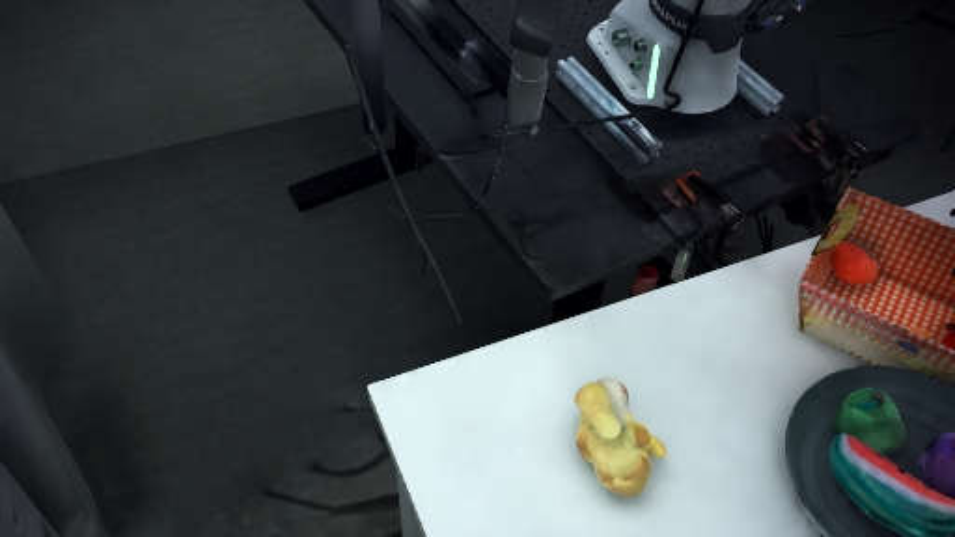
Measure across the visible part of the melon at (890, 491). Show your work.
Real span ≈ 5.7 cm
Opposite edges: (873, 519), (904, 470)
Apparent span = √((904 - 873)² + (519 - 470)²) = 58 px
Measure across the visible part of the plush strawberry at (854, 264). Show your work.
Real span ≈ 4.9 cm
Opposite edges: (846, 281), (864, 244)
Apparent span = √((864 - 846)² + (281 - 244)²) = 41 px
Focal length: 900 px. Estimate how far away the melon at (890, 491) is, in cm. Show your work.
Distance = focal length · real span / apparent span = 900 · 5.7 / 58 = 88.4 cm
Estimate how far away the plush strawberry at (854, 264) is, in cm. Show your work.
Distance = focal length · real span / apparent span = 900 · 4.9 / 41 = 107.6 cm
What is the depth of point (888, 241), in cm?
108.2
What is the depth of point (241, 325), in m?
1.986
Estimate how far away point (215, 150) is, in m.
2.338
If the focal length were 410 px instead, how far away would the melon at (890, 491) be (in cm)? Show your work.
Distance = focal length · real span / apparent span = 410 · 5.7 / 58 = 40.3 cm
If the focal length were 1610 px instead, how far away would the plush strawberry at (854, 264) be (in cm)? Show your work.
Distance = focal length · real span / apparent span = 1610 · 4.9 / 41 = 192.4 cm
